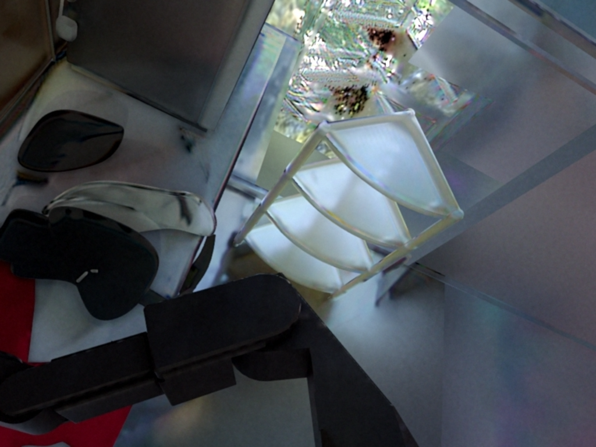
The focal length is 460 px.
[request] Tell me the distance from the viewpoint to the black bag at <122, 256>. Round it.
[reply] 79 centimeters
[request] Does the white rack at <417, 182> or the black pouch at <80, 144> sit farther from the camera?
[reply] the white rack
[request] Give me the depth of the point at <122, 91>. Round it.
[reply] 101 centimeters
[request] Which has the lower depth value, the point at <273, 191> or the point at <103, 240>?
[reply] the point at <103, 240>
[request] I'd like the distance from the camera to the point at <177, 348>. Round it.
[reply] 47 centimeters
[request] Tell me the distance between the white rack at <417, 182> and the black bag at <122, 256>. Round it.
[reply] 87 centimeters
